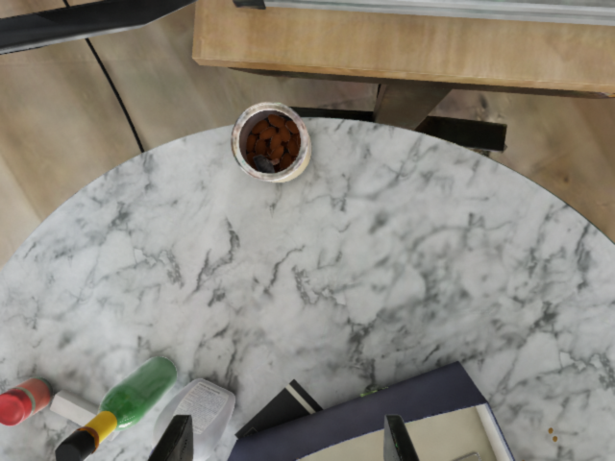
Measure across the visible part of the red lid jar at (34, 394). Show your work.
Real span ≈ 4.3 cm
Edge pixels: (25, 380), (43, 408)
Span in the image = √((43 − 25)² + (408 − 380)²) = 33 px
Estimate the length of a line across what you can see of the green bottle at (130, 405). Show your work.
Real span ≈ 4.8 cm
Edge pixels: (114, 385), (141, 419)
Span in the image = √((141 − 114)² + (419 − 385)²) = 43 px
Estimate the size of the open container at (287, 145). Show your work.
Real span ≈ 8.7 cm
Edge pixels: (271, 101), (271, 182)
Span in the image = 182 − 101 = 81 px
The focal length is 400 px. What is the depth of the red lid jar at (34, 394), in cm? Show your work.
Depth = focal length × real span / span in the image = 400 × 4.3 / 33 = 52.1 cm
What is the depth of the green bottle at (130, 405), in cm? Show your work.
Depth = focal length × real span / span in the image = 400 × 4.8 / 43 = 44.7 cm
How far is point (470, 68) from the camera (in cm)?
49.6
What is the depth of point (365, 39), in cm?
50.6
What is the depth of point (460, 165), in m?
0.48
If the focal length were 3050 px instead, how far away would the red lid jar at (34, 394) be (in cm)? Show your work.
Depth = focal length × real span / span in the image = 3050 × 4.3 / 33 = 397.4 cm
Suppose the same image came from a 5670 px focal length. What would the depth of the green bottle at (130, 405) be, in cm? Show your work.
Depth = focal length × real span / span in the image = 5670 × 4.8 / 43 = 632.9 cm
